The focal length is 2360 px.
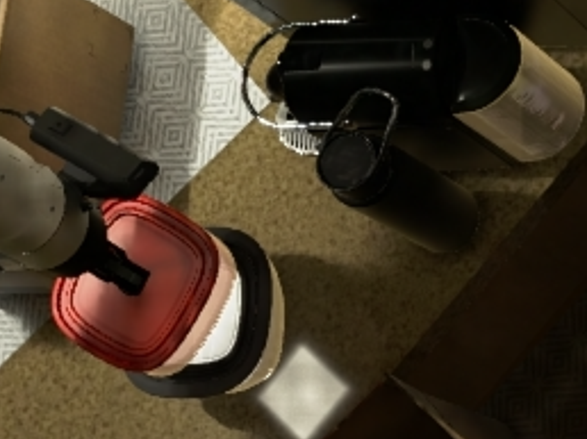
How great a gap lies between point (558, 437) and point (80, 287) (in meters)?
0.566

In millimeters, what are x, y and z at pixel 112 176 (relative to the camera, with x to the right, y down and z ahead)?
(-165, -40, 2171)

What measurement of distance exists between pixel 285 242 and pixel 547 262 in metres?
0.646

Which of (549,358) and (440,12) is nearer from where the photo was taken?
(440,12)

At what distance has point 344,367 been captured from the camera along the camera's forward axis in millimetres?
2459

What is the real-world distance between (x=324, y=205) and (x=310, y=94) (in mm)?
242

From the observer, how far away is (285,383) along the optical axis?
2485 mm

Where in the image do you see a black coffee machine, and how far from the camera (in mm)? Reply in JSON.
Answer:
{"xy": [378, 60], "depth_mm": 2261}

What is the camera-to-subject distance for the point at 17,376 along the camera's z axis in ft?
8.642

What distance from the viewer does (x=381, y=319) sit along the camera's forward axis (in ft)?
8.049

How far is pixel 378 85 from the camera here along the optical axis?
2263 millimetres

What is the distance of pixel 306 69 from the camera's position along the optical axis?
2.294 m

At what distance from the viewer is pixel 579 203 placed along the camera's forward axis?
3.025m

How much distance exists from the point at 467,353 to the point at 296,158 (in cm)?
63.3

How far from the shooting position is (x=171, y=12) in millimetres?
2656

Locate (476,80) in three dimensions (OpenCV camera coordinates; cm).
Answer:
(17.4, -13.2, 224.2)

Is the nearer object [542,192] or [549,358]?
[542,192]
